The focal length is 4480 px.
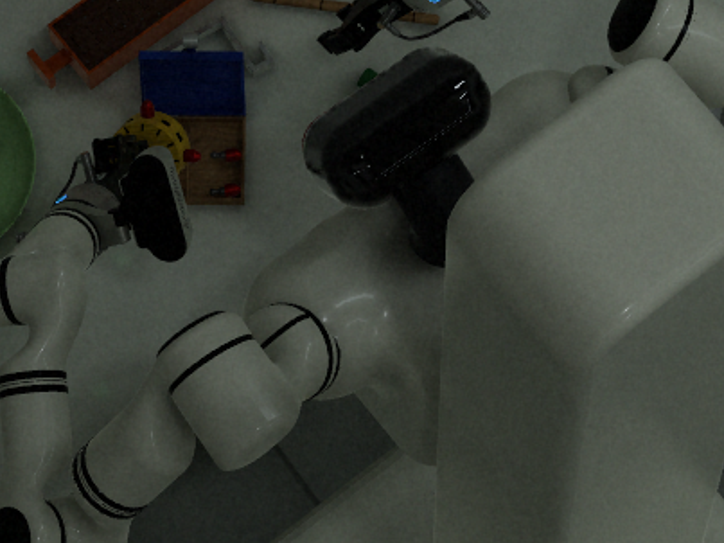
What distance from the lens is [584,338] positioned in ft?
10.221

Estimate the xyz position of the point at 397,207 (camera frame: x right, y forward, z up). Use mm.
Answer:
(29, 3655, 52)

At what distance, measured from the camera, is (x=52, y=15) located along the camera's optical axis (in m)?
4.233

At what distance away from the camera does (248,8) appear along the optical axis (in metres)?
4.234

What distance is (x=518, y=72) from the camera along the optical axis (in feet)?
13.820

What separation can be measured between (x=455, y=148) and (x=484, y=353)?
292mm

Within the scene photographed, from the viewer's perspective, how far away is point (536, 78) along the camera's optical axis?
12.125ft

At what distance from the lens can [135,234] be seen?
383.6 centimetres

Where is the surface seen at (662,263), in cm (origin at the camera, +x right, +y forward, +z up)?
(20.8, 311.4, 0.6)

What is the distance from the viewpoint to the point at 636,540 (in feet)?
12.449

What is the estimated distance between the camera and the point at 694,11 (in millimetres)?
3616

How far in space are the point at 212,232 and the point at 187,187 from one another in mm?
48

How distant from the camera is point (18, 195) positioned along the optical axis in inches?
164.05

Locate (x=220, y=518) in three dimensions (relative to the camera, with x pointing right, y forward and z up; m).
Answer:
(-0.153, 4.845, -0.267)
